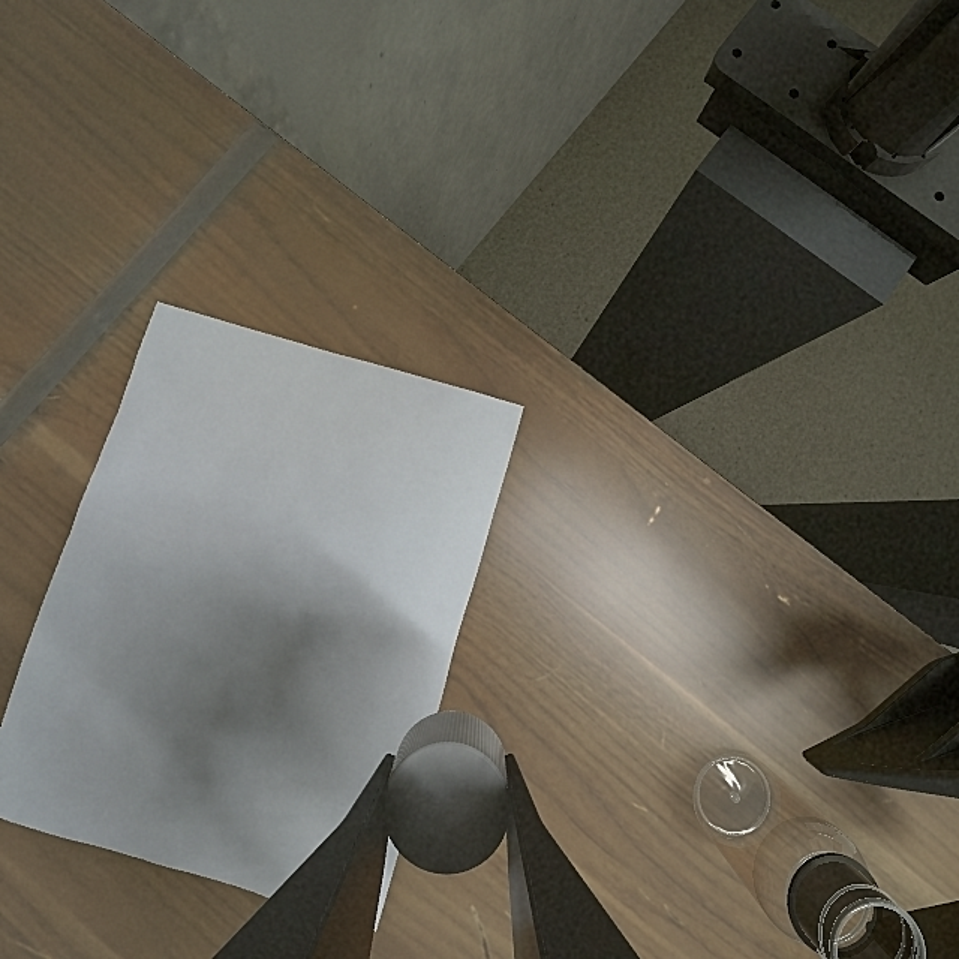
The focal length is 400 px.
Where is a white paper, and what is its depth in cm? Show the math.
Pixel: (273, 463)
Edge pixels: (175, 868), (326, 350)
Size in the image = √((326 - 175)² + (868 - 350)²) = 540 px
True size ≈ 28.0 cm
Distance from the camera = focal length × true size / size in the image = 400 × 28.0 / 540 = 20.7 cm
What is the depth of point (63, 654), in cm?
20.9
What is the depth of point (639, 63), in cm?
121.2
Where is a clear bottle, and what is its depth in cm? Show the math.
Pixel: (797, 871)
Edge pixels: (757, 903), (848, 836)
Size in the image = √((848 - 757)² + (903 - 836)²) = 113 px
True size ≈ 4.6 cm
Distance from the camera = focal length × true size / size in the image = 400 × 4.6 / 113 = 16.3 cm
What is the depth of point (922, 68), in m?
0.187
